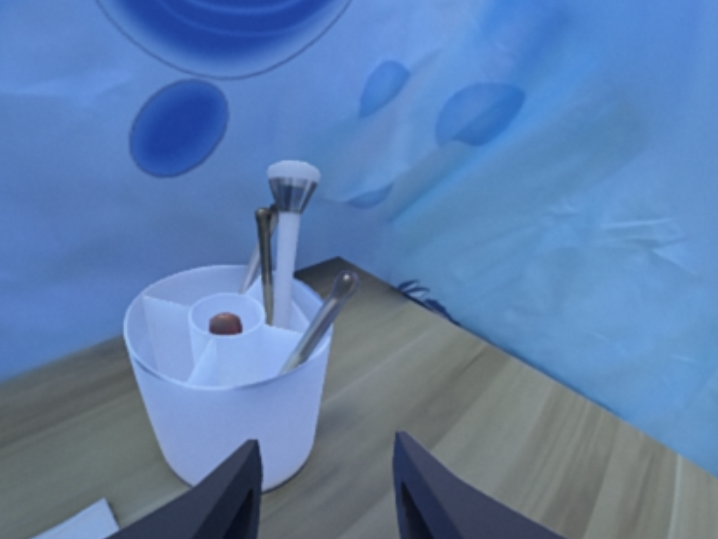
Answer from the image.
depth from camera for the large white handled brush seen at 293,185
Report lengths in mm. Maybe 236 mm.
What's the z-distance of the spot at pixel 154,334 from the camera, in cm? Depth: 22.3 cm.
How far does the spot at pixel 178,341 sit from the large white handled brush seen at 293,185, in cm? About 12.2 cm, straight-line.
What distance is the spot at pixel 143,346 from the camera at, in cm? The spot at pixel 143,346 sits about 21.6 cm away.
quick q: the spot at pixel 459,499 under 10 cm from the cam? yes
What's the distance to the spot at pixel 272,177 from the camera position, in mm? It's about 238 mm away.
